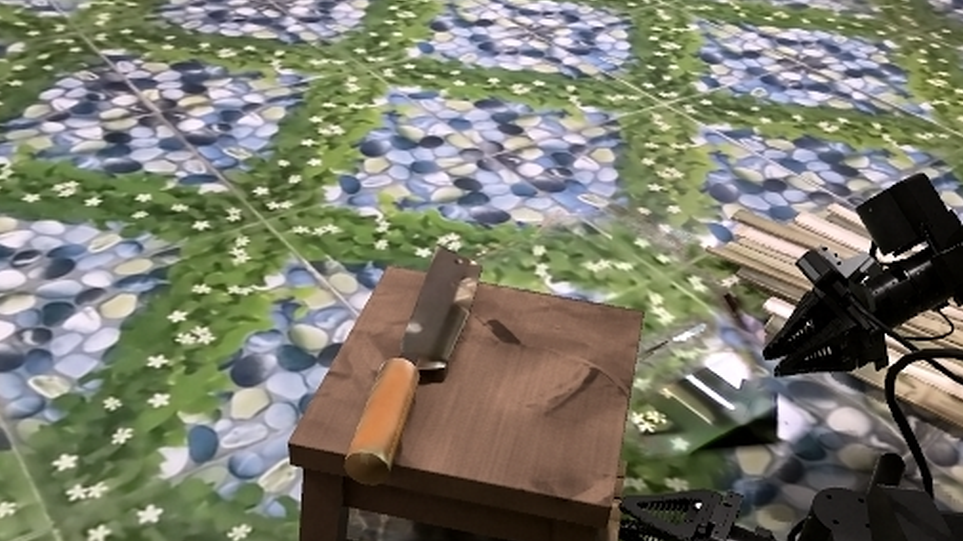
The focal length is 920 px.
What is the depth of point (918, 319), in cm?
126.5
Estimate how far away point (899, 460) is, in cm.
104.3
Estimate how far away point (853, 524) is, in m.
0.73
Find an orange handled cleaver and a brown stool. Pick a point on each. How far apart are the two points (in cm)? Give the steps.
Orange handled cleaver: at (452, 282), depth ≈ 83.8 cm
Brown stool: at (540, 477), depth ≈ 66.5 cm
Gap in the image plane ≈ 17.0 cm
Depth gap = 83.8 − 66.5 = 17.3 cm
Distance = √(gap in the image plane² + depth gap²) = √(17.0² + 17.3²) = 24.3 cm
